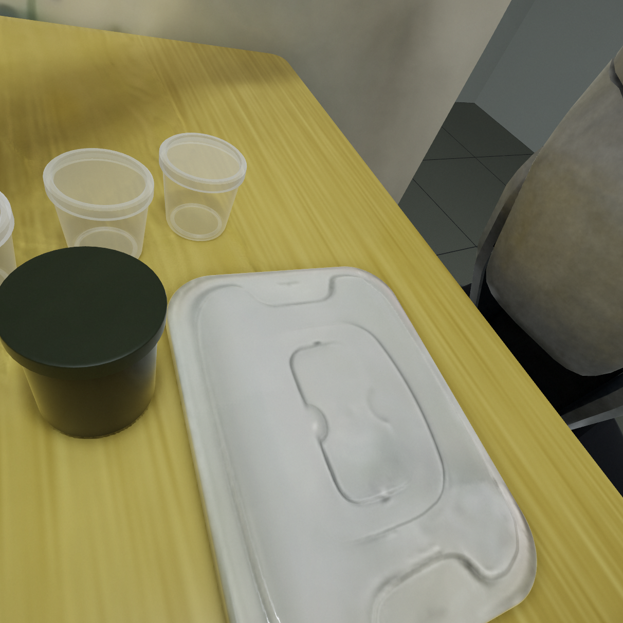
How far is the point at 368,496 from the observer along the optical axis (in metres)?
0.220

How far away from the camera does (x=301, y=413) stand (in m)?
0.236

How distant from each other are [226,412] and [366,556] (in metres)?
0.096

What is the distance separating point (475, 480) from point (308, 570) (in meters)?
0.110

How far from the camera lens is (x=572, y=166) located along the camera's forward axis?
1.006 feet

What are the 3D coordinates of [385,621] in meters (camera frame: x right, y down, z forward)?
(0.032, 0.135, 0.188)

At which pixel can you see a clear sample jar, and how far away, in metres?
[204, 196], 0.275 metres

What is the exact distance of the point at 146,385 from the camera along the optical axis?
0.666 ft

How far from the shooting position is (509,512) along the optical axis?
23.7 centimetres

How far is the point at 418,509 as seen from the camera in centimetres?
22.2

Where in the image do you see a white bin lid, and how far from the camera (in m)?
[354,408], 0.249 m

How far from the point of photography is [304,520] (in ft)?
0.663

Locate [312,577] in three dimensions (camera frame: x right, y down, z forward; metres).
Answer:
(0.001, 0.117, 0.189)

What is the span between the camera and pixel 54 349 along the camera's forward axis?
0.153 metres

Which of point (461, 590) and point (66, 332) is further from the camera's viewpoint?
point (461, 590)

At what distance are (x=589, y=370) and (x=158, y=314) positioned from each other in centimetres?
35.7

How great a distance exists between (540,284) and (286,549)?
0.294m

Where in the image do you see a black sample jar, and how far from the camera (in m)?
[80,340], 0.158 m

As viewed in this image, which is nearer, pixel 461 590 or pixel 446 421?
pixel 461 590

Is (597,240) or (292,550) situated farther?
(597,240)
